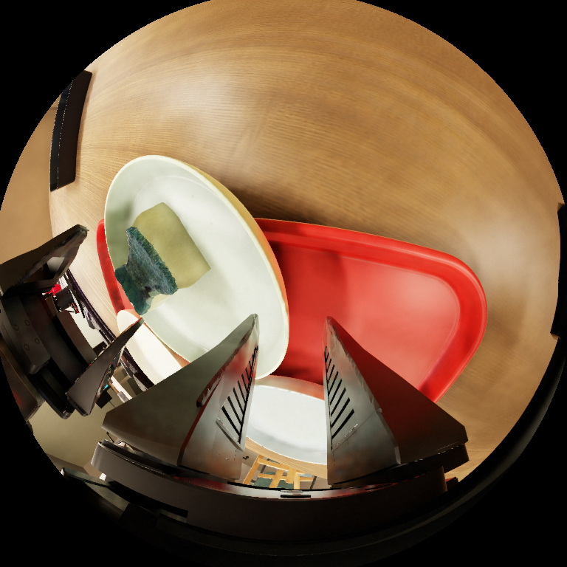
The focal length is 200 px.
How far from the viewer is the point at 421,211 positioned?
8.2 centimetres

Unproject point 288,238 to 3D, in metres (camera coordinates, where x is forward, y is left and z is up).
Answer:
(0.103, -0.002, 0.023)

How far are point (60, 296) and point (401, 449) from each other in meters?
0.762

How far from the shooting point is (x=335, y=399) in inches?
2.58

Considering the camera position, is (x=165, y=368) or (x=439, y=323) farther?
(x=165, y=368)

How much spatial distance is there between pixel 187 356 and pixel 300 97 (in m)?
0.233

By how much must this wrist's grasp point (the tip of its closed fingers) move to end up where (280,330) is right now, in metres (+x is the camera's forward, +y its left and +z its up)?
(0.024, 0.006, -0.010)

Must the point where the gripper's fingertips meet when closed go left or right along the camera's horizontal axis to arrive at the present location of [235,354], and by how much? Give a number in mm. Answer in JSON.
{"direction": "left", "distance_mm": 19}

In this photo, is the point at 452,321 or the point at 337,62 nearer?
the point at 337,62

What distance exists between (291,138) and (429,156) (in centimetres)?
7.3

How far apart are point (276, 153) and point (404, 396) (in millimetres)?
121

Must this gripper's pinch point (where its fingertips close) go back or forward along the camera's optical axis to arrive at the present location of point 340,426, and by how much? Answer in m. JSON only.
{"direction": "back", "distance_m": 0.043}

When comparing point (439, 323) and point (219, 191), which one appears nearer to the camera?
point (219, 191)

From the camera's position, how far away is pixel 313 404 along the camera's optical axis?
0.530 feet

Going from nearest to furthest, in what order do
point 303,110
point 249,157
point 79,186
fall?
1. point 303,110
2. point 249,157
3. point 79,186

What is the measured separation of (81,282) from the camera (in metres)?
0.369

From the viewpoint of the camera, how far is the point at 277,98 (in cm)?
8.1

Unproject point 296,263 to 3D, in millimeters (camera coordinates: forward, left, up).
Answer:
(117, -8, 12)

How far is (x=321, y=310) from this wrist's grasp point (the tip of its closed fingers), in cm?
3.1

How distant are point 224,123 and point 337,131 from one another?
7.1 cm

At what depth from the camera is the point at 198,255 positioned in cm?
11.7

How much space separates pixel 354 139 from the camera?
0.079 meters

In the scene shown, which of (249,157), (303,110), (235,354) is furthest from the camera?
(249,157)

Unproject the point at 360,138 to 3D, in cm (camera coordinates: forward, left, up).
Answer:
(7.8, -3.9, 7.3)

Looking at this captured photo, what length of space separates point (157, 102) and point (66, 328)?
0.205 meters

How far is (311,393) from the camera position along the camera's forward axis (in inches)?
5.15

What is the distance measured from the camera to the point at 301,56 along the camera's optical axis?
0.062 meters
